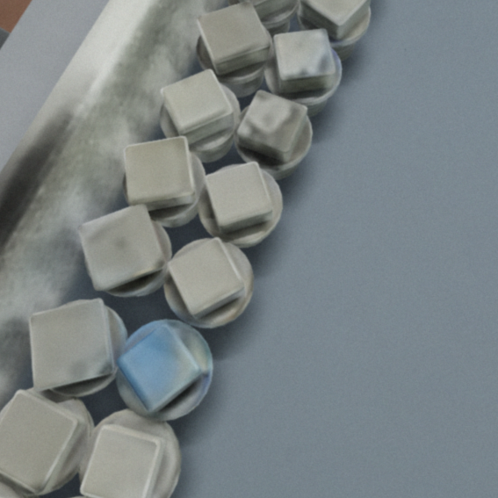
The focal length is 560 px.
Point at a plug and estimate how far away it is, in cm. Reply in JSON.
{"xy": [133, 239], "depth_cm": 16.1}
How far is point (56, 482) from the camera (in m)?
0.146
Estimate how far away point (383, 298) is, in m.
0.180
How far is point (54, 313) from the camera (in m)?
0.154
